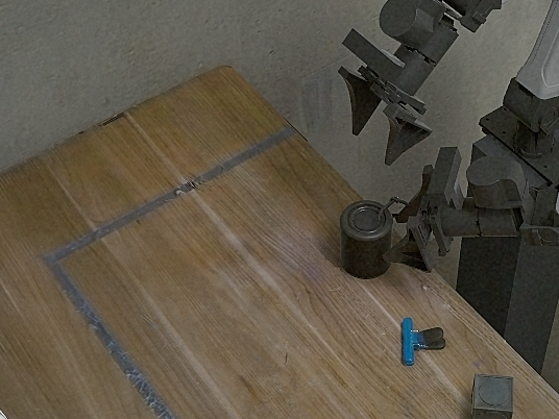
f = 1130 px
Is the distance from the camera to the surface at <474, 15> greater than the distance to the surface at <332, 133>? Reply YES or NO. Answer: NO
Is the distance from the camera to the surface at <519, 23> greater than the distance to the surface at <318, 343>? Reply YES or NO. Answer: YES
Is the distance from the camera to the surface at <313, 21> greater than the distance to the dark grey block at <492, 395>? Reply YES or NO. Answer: YES
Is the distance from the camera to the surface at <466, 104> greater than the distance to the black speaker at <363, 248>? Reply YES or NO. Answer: YES
